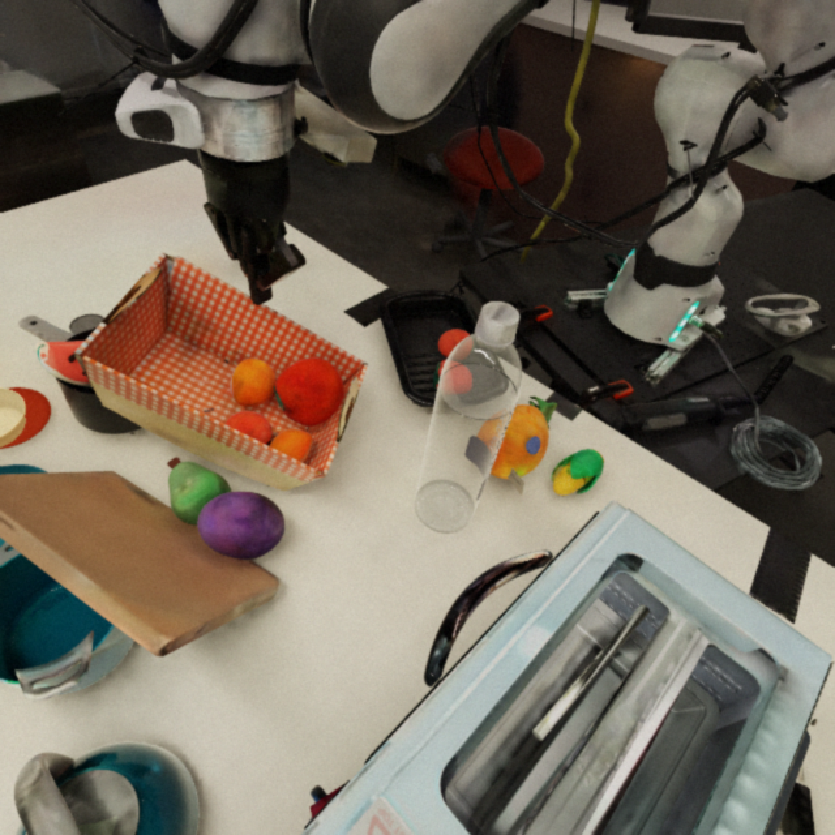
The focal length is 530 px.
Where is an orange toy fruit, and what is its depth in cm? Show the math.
Location: (247, 377)
Endpoints: (253, 359), (253, 405)
Apparent size = 405 − 359 = 46 px
True size ≈ 5.5 cm
Depth = focal length × true size ÷ apparent size = 530 × 5.5 ÷ 46 = 63.4 cm
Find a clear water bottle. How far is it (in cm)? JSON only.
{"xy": [474, 418], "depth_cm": 45.2}
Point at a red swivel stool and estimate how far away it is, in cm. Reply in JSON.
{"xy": [466, 163], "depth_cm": 195.7}
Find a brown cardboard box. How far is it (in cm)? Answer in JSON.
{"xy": [184, 590], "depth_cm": 44.7}
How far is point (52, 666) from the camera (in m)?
0.406
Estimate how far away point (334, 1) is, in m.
0.301
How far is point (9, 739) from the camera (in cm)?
44.2
